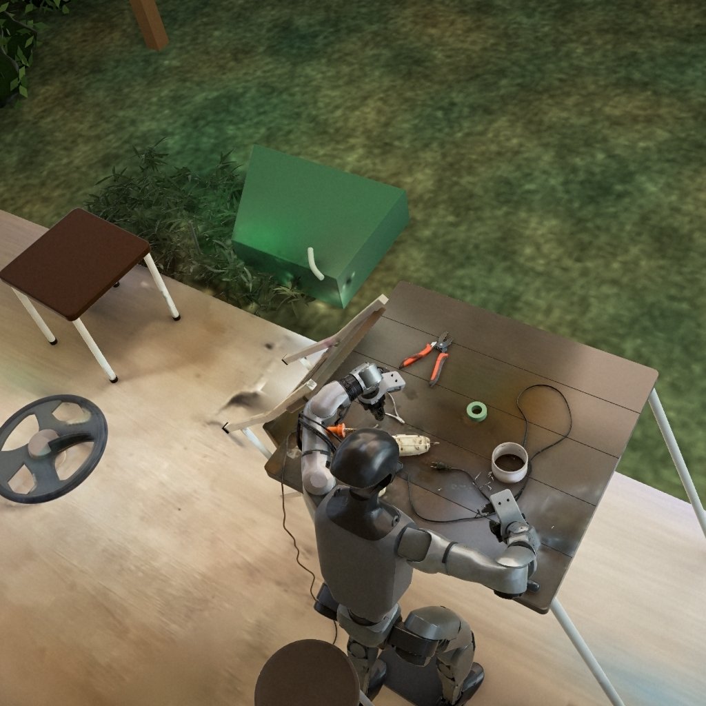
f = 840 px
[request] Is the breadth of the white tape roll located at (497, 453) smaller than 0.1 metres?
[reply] yes
